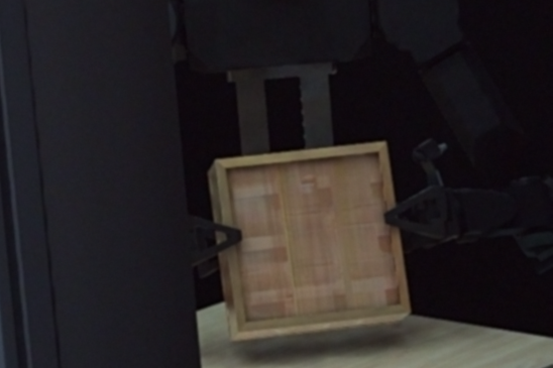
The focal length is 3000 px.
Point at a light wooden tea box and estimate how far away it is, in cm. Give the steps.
Location: (301, 242)
Opposite edges: (297, 151), (320, 331)
Apparent size = √((320 - 297)² + (331 - 151)²) = 181 px
True size ≈ 23.7 cm
Depth = focal length · true size / apparent size = 3000 · 23.7 / 181 = 392.8 cm
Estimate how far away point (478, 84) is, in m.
4.246
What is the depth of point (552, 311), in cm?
504.4
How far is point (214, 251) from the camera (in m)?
3.887
